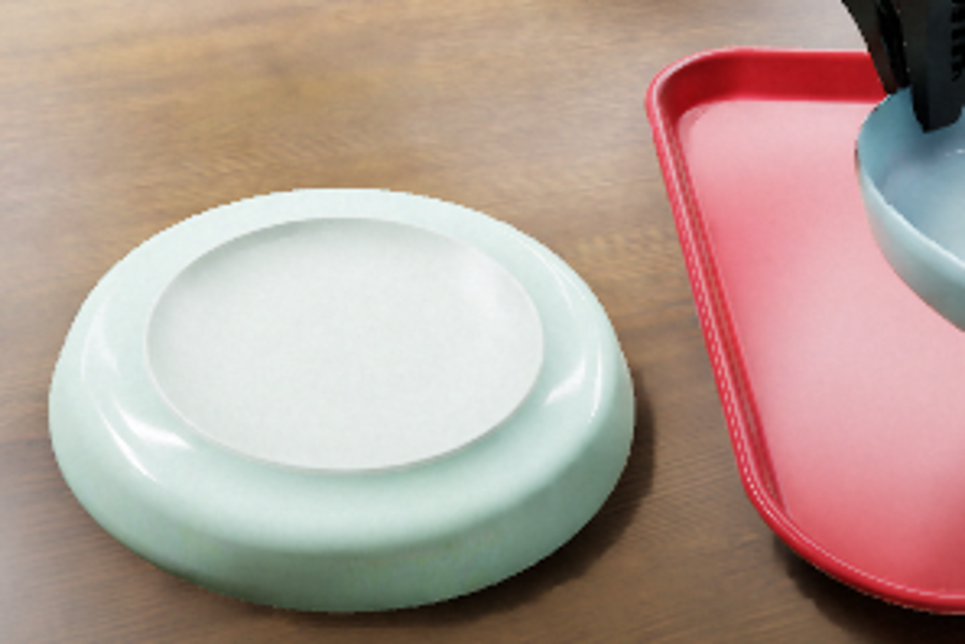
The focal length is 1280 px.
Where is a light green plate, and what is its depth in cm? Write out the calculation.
Location: (378, 483)
Edges: (48, 400), (632, 400)
Apparent span = 632 − 48 = 584 px
Real span ≈ 17.3 cm
Distance = focal length × real span / apparent span = 1280 × 17.3 / 584 = 37.9 cm
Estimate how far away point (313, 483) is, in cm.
34.9
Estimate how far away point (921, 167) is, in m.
0.368
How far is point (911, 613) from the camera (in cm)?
35.4
